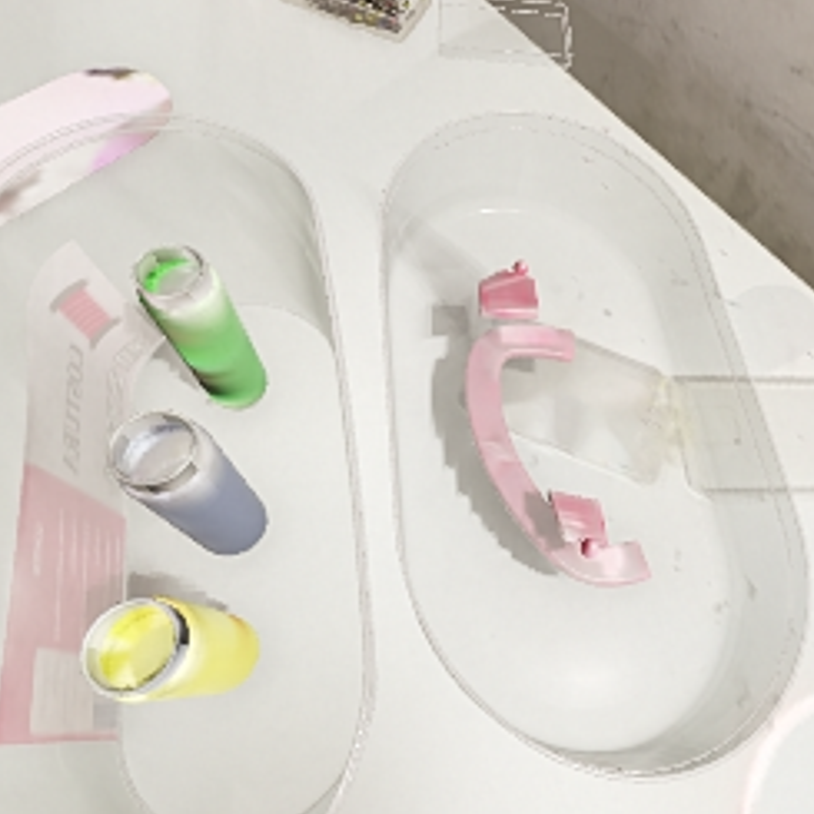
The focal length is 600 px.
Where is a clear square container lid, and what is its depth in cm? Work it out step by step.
Position in the image: (483, 28)
Edge pixels: (438, 24), (571, 35)
Apparent size = sqrt((571 - 438)^2 + (35 - 24)^2) = 133 px
Real size ≈ 6.1 cm
Distance = focal length * real size / apparent size = 600 * 6.1 / 133 = 27.5 cm
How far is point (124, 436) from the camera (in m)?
0.109
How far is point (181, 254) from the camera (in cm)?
13.1
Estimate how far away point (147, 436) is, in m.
0.113
